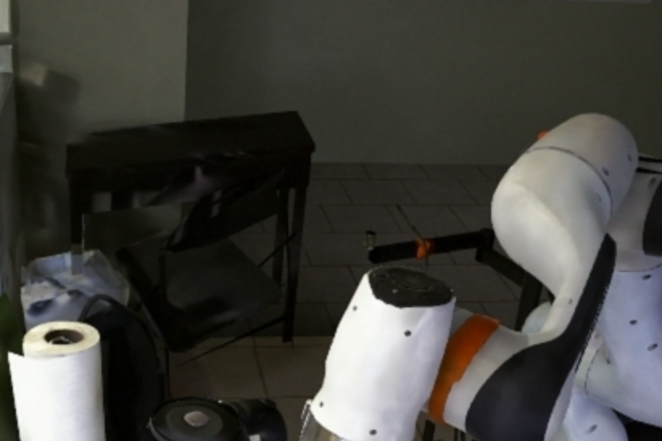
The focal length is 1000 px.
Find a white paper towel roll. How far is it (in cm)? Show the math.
Pixel: (53, 440)
Edge pixels: (21, 439), (104, 434)
Size in pixels = √((104 - 21)² + (439 - 434)²) = 83 px
True size ≈ 9.8 cm
Depth = focal length · true size / size in pixels = 1000 · 9.8 / 83 = 118.1 cm
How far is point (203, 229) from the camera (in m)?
2.775
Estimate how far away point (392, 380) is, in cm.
76.7
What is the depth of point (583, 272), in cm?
89.5
